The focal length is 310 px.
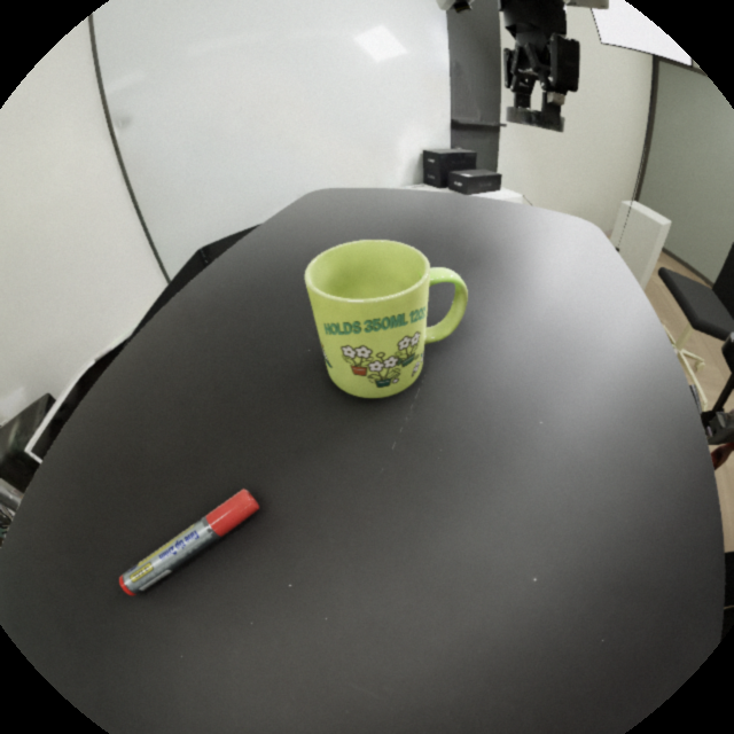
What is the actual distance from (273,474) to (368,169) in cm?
108.5

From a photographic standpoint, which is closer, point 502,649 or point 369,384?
point 502,649

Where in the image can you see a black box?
(490,180)

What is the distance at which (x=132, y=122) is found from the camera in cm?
47.7

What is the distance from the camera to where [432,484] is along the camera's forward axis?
19.4cm

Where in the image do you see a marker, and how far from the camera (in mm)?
(200,535), 159 mm

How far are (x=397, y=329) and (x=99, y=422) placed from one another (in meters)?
0.326

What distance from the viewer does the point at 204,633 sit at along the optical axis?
0.125 m

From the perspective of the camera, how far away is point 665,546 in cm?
12.5

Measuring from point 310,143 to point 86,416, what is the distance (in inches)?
37.68

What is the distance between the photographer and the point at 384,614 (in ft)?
0.456

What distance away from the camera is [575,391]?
23.1cm

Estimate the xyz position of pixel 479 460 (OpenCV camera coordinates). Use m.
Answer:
(0.080, 0.066, 0.202)

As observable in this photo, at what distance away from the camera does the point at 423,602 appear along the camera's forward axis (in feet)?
0.465

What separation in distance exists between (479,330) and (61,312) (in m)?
1.209

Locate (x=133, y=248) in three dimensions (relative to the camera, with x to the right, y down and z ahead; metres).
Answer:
(-0.725, -0.369, 0.719)

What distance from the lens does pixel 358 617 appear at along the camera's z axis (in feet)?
0.454

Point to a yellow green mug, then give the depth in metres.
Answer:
(360, 338), 0.196 metres

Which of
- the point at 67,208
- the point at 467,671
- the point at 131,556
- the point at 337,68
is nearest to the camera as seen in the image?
the point at 467,671

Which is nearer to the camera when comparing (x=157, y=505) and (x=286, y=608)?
(x=286, y=608)
